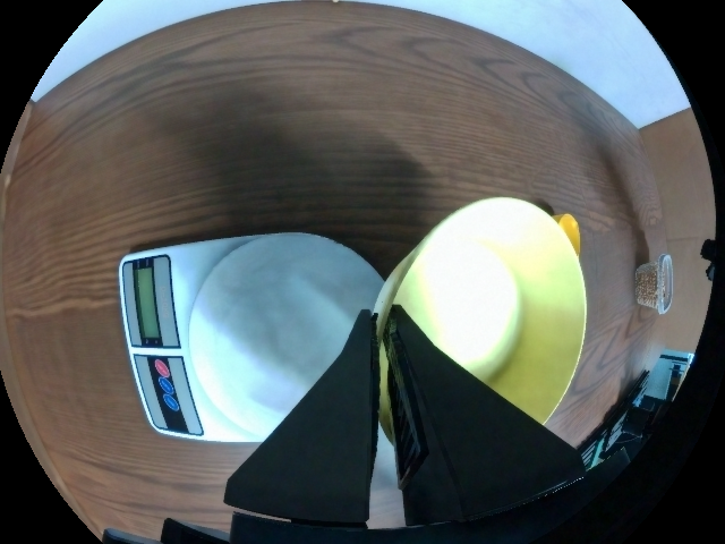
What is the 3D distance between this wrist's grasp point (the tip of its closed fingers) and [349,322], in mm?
62

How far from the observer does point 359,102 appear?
0.20 metres

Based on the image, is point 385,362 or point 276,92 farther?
point 276,92

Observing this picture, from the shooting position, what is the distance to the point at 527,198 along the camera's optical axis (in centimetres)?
24.5

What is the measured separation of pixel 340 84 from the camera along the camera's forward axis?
0.20m

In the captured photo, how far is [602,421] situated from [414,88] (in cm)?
66.6

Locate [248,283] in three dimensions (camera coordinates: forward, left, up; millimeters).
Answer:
(146, 69, -7)

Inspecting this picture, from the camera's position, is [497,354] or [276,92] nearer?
[497,354]

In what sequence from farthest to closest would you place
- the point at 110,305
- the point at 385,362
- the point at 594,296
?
the point at 594,296 > the point at 110,305 > the point at 385,362

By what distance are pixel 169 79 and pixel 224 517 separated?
18.45 inches

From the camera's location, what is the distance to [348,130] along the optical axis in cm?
20.2

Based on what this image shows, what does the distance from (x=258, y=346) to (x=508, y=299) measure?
0.15 metres

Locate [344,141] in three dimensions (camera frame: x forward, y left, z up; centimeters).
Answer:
(20.1, 1.5, 11.1)

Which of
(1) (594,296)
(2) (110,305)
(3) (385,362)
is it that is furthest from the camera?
(1) (594,296)

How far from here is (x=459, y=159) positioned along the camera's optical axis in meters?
0.23

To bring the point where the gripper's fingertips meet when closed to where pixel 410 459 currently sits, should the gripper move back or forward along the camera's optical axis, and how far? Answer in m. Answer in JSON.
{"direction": "back", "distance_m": 0.045}

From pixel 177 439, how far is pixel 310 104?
0.33 m

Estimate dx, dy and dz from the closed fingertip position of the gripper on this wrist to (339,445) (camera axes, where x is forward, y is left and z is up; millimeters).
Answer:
(-65, 10, -9)

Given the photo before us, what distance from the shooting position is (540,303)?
0.406ft

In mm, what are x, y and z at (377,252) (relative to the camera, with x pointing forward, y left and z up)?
(204, -12, 16)

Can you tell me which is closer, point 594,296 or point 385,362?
point 385,362

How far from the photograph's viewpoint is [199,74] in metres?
0.17

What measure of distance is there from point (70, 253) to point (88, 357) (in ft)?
0.34

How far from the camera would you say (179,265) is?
0.490 feet

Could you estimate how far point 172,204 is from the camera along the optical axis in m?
0.17

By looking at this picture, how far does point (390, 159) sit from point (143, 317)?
24.3cm

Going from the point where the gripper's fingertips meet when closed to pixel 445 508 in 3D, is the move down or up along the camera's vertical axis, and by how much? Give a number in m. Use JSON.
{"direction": "down", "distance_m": 0.016}
